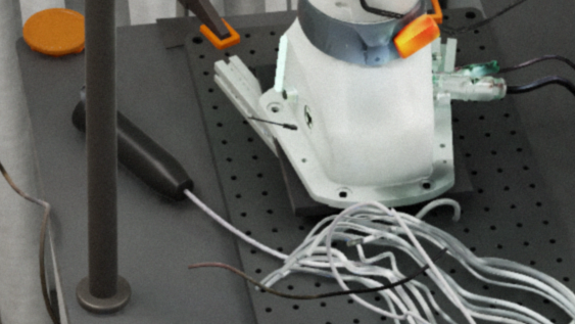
**Does the gap between the lens and pixel <237, 283> exceed 5.8 m? True or false?**
false

**Tell me the distance from the viewpoint to the round orange lid at <43, 30>. In m, please. A rough figure will do.**
3.2 m

**Compute the depth of pixel <181, 183> in camera coordinates. In m, please. A rough figure will do.**
3.0 m

**From this vantage point, how far off is pixel <532, 207> (m)? A rough figure will do.**
3.0 m

**Let me know the depth of pixel <536, 191>. In m, please. A rough figure will do.**
3.1 m

